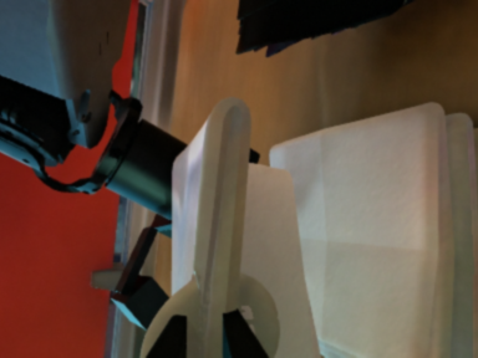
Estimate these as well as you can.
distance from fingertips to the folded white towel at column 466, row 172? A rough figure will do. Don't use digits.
Six inches.
